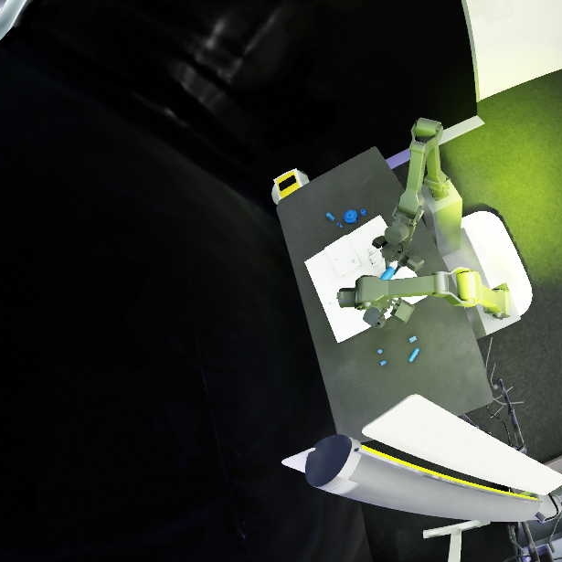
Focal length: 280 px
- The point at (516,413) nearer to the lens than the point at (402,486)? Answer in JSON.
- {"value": false}
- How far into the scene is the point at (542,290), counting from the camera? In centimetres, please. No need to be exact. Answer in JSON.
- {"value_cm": 121}
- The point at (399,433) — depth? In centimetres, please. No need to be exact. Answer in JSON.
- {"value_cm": 13}
